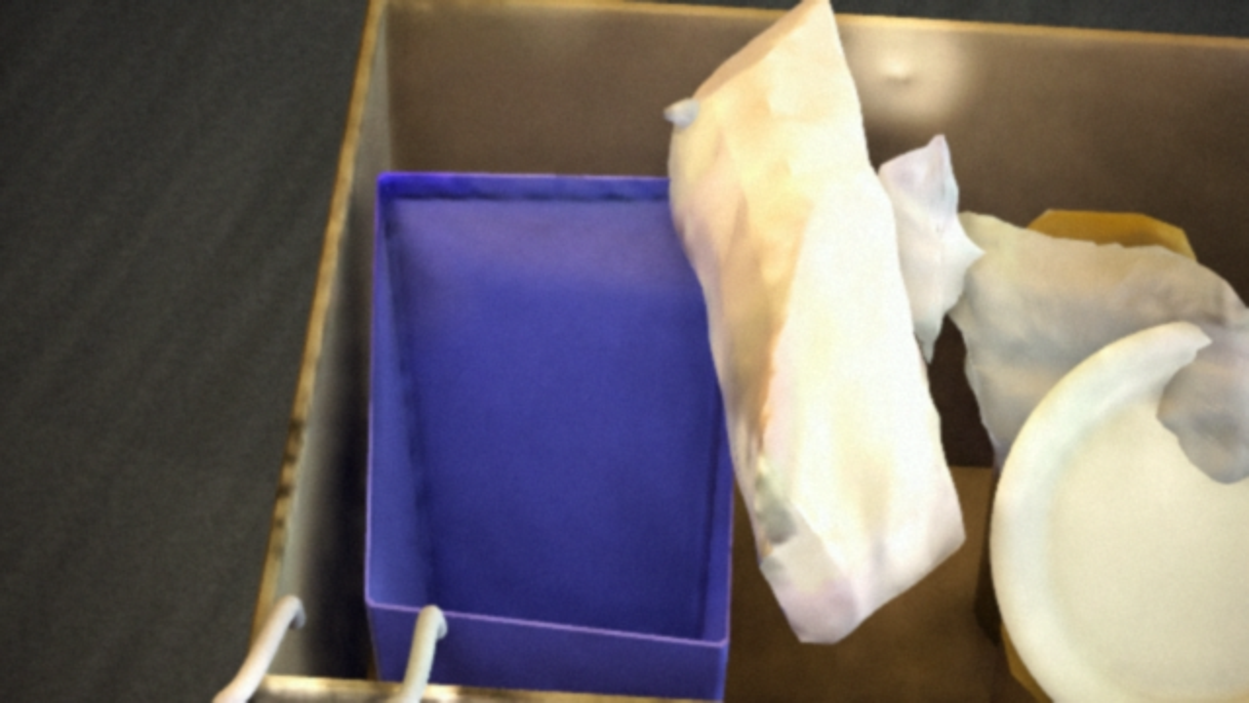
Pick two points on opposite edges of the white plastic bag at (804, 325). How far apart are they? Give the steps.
Actual size ≈ 7.6 cm
Opposite edges: (710, 349), (907, 300)
Size in the image = √((907 - 710)² + (349 - 300)²) = 203 px
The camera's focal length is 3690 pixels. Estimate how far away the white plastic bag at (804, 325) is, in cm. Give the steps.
Distance from the camera = focal length × actual size / size in the image = 3690 × 7.6 / 203 = 138.1 cm
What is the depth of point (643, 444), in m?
1.554
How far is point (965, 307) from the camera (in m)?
1.428
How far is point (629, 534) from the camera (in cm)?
159.2
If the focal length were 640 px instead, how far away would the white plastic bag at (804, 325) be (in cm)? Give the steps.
Distance from the camera = focal length × actual size / size in the image = 640 × 7.6 / 203 = 24.0 cm
